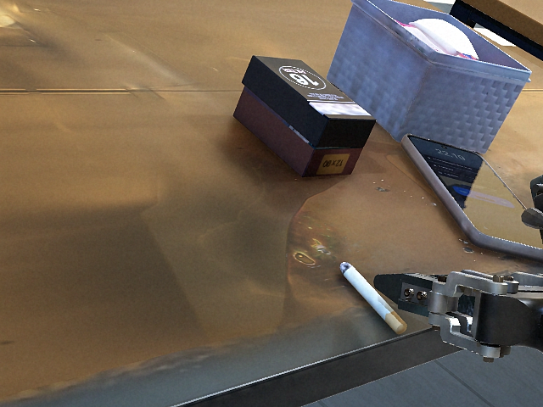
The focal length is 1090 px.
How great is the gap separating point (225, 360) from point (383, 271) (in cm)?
19.0

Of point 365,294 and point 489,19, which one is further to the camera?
point 489,19

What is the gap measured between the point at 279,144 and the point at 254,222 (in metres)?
0.128

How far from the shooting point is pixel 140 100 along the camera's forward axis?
31.93 inches

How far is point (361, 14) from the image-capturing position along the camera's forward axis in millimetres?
993

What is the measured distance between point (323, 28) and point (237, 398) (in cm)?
72.9

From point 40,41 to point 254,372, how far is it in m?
0.398

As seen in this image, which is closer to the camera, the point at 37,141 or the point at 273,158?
the point at 37,141

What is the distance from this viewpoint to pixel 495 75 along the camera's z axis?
957 millimetres

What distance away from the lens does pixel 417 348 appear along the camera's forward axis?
664 millimetres

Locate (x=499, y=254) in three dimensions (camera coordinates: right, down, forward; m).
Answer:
(0.168, 0.038, 0.808)

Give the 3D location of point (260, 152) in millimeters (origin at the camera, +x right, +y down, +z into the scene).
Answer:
(-8, -38, 810)

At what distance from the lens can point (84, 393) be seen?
481mm

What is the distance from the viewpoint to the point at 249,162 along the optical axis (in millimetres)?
785

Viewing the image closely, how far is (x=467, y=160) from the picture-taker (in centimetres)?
94.0

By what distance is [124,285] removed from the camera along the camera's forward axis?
1.880 ft

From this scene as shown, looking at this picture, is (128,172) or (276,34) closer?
(128,172)

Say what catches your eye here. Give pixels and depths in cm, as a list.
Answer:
- white cigarette (383, 307): 64.7 cm
- black smartphone (465, 191): 86.9 cm
- cigarette pack (343, 124): 79.2 cm
